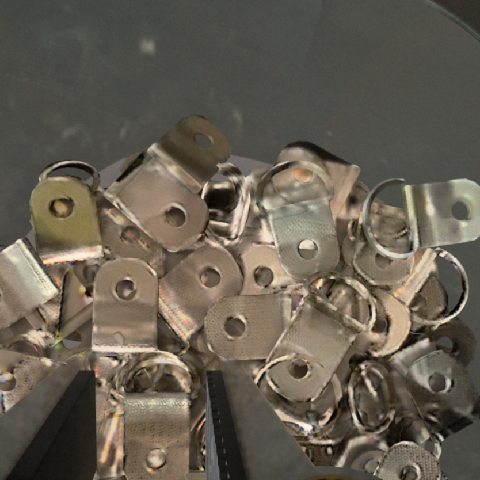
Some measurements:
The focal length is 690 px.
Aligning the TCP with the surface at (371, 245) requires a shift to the right.
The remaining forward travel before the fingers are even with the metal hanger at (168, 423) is 0.6 inches.
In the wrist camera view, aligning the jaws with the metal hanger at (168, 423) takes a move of 0.1 inches to the right and 0.2 inches down.
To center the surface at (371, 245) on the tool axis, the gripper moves 1.9 inches to the right and 1.3 inches up.
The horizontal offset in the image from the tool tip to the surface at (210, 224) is 0.5 inches to the right.
